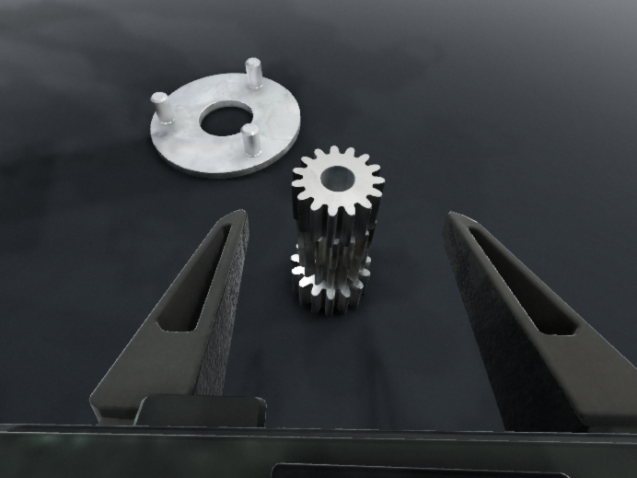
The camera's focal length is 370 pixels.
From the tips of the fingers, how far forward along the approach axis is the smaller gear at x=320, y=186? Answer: 41 millimetres.
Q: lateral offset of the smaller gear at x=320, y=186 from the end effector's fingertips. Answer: Left 7 millimetres.
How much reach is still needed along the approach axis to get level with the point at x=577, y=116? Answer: 246 millimetres.
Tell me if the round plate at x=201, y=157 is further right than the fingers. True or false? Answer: False.
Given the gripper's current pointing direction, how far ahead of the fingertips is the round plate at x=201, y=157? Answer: 183 millimetres.
